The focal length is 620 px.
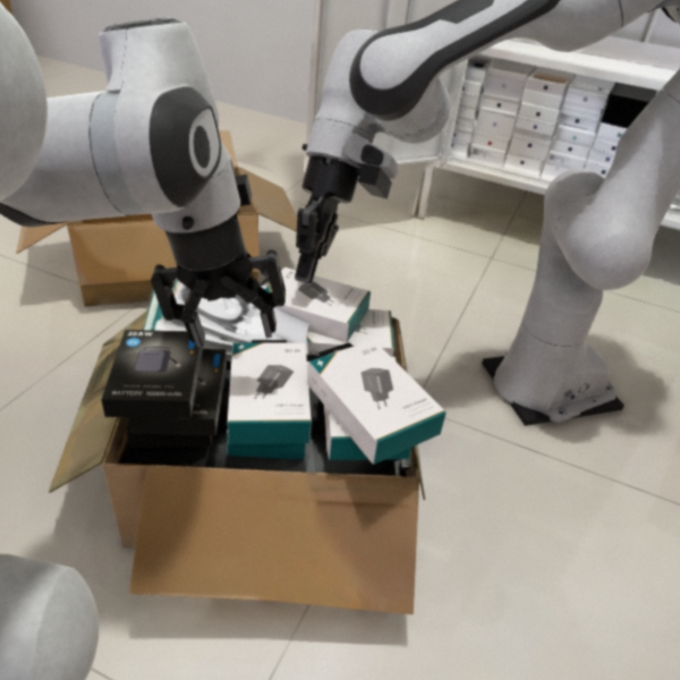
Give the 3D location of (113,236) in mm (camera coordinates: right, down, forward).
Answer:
(-423, -194, 1158)

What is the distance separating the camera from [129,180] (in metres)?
0.46

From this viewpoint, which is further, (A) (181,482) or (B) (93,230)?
(B) (93,230)

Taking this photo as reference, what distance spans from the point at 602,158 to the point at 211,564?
1.24 meters

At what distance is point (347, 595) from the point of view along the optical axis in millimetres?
723

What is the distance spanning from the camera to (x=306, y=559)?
0.73m

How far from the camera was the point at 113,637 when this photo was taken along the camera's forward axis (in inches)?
29.03

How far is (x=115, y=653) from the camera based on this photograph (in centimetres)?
72.3

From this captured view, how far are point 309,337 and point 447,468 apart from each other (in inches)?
12.23

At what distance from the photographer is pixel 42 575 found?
0.39 m

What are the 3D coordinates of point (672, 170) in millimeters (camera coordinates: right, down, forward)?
(445, -227, 831)

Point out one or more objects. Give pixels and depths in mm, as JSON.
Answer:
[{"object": "white charger box", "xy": [268, 377], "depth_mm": 783}, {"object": "small white box", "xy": [589, 137], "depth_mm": 1425}, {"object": "battery box", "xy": [136, 391], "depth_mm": 707}]

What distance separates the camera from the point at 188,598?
783 millimetres

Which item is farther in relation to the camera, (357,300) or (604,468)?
(604,468)

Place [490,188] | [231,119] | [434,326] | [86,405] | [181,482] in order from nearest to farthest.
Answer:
[181,482]
[86,405]
[434,326]
[490,188]
[231,119]

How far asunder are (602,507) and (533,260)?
0.75m

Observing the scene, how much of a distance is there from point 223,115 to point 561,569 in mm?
1858

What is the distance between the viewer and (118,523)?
79.5cm
